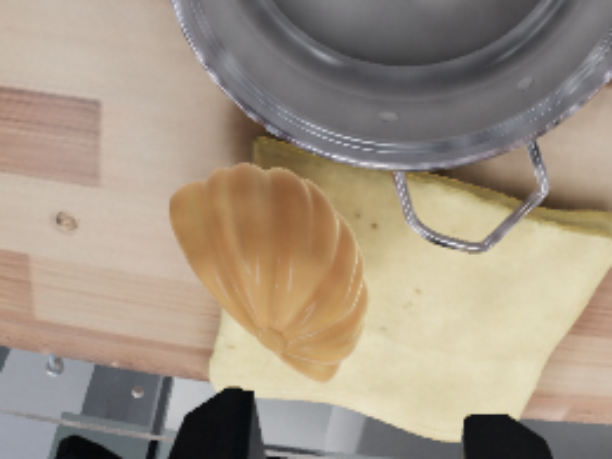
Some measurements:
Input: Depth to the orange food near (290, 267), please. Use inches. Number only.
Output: 6.5
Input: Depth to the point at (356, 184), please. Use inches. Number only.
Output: 7.9
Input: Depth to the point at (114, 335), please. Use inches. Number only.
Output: 10.0
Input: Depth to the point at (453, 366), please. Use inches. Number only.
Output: 9.5
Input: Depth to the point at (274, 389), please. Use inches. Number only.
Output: 10.1
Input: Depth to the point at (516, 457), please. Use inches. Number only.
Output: 4.1
